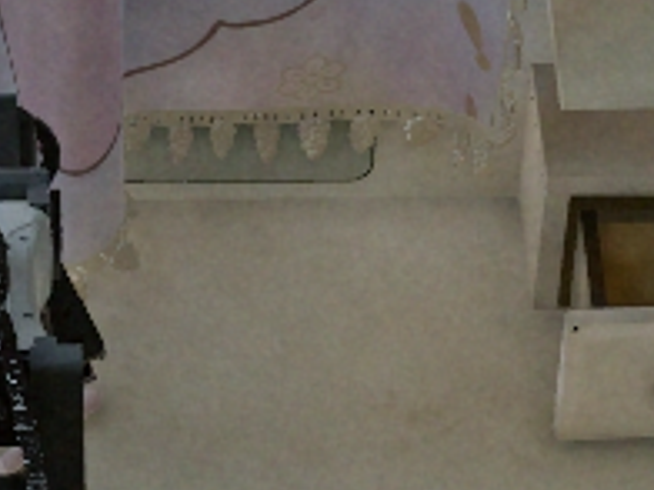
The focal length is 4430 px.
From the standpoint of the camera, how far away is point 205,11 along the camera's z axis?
9.044 ft

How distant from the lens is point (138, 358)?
2806 mm

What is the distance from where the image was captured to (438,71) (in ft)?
9.244

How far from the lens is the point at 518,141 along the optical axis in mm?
2883

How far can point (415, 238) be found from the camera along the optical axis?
2.890 meters

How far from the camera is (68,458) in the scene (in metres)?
2.182

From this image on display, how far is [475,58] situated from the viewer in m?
2.794
